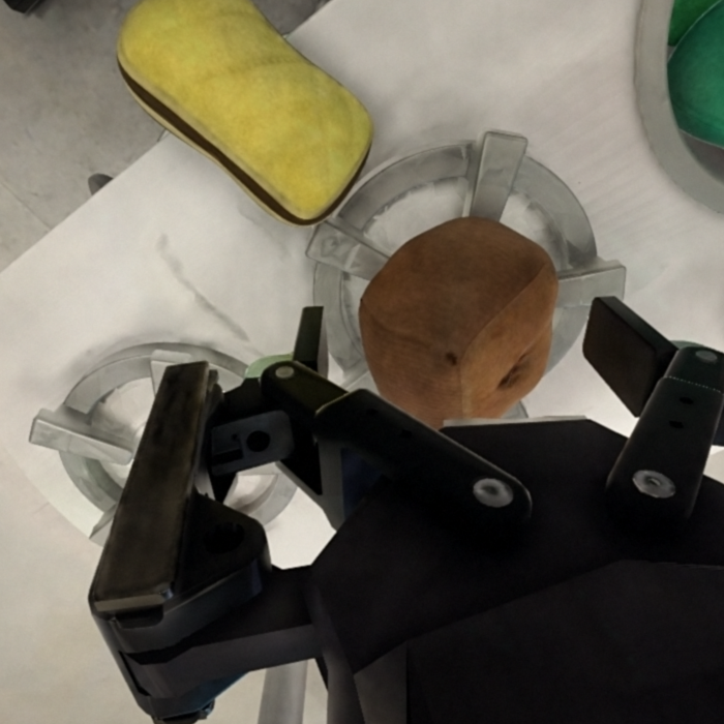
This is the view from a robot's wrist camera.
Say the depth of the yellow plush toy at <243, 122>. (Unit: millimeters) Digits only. 151
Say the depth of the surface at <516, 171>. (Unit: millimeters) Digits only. 184
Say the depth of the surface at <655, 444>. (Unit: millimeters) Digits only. 84
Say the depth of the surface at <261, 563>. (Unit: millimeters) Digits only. 73
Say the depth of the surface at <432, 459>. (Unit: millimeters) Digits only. 82
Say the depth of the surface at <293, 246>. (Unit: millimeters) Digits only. 224
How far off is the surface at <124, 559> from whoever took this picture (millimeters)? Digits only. 68
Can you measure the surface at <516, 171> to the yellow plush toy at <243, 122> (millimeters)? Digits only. 101
